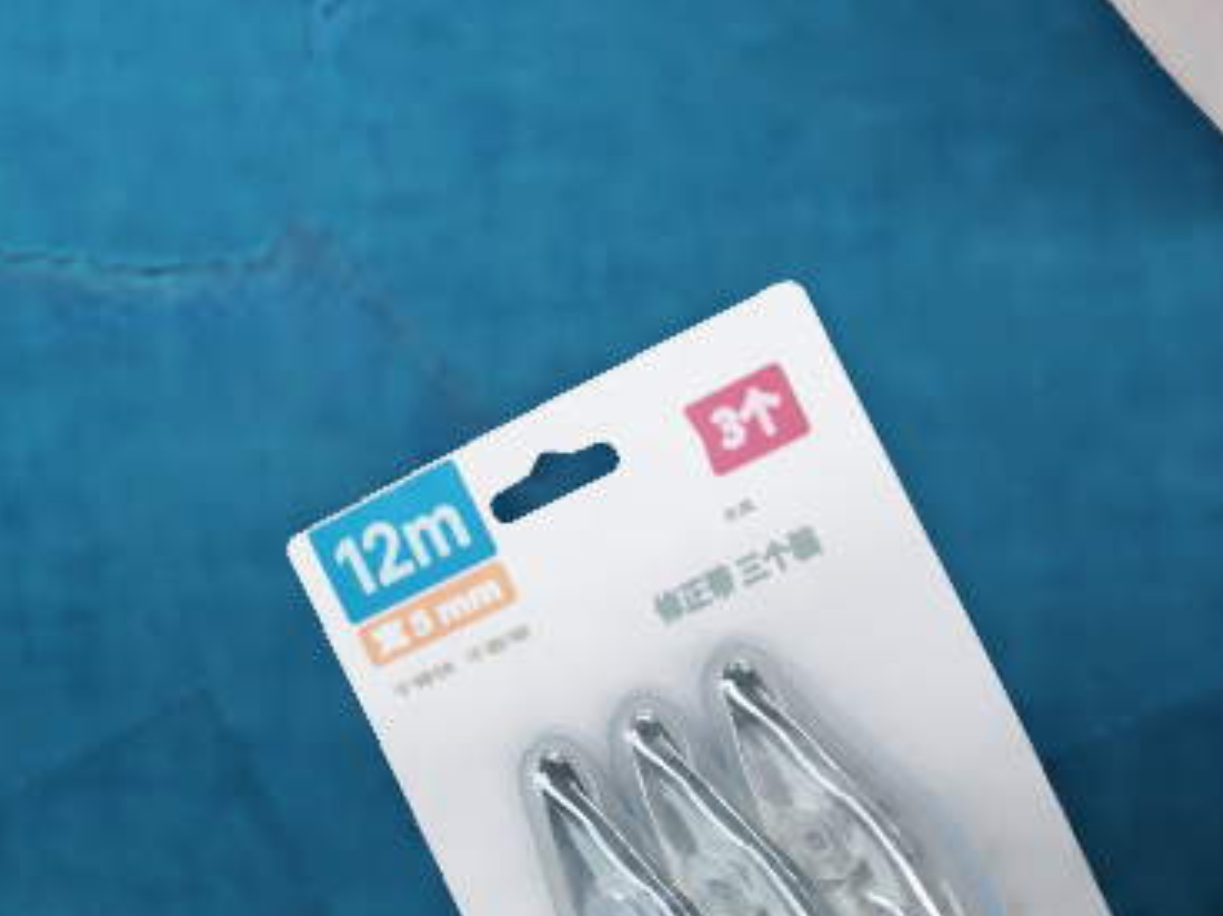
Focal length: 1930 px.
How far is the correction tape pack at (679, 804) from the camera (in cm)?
40.2
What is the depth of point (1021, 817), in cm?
37.6
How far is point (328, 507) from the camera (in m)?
0.42
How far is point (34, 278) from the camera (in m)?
0.44
